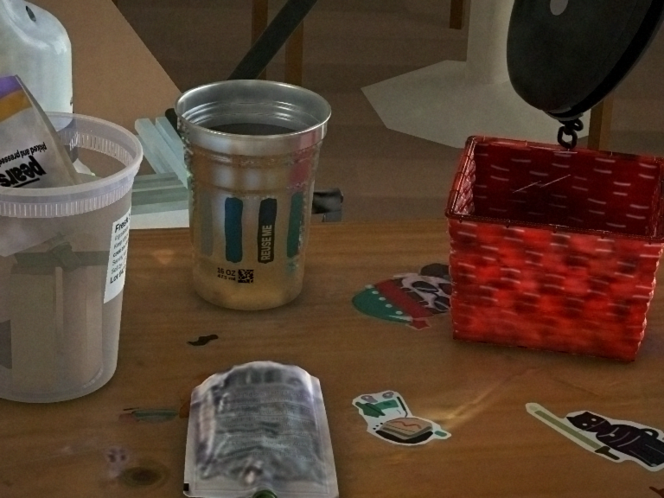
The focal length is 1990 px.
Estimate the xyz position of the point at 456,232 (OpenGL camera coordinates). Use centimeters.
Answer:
(7.4, 1.0, -118.6)

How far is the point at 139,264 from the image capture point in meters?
1.300

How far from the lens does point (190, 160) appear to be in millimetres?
1217

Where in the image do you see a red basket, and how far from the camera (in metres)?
(550, 216), 1.299 metres

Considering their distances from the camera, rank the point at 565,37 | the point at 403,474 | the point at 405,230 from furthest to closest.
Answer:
the point at 405,230
the point at 565,37
the point at 403,474

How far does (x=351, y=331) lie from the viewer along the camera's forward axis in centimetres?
122.8

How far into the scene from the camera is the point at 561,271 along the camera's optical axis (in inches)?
46.64

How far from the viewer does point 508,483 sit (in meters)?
1.075

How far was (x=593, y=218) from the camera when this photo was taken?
129.5 centimetres

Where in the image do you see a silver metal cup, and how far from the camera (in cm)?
(249,127), 127.5 cm

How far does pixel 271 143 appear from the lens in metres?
1.188

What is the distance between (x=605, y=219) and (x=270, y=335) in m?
0.239

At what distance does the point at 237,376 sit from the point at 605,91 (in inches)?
11.22

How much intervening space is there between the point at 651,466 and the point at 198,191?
326mm

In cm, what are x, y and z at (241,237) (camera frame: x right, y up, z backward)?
(-5.5, 0.7, -122.0)

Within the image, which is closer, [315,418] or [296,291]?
[315,418]

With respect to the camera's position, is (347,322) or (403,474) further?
(347,322)

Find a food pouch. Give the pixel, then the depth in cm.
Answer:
(240, 442), 107.0 cm

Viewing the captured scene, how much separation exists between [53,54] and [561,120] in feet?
1.929

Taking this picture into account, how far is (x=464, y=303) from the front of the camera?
1209mm
